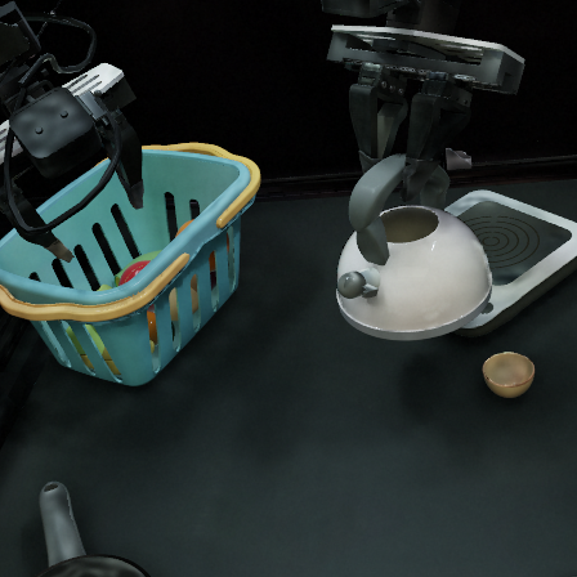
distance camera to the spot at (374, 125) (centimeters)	73.7
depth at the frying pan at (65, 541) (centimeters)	73.3
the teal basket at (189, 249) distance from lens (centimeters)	86.5
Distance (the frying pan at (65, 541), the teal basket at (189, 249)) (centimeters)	27.0
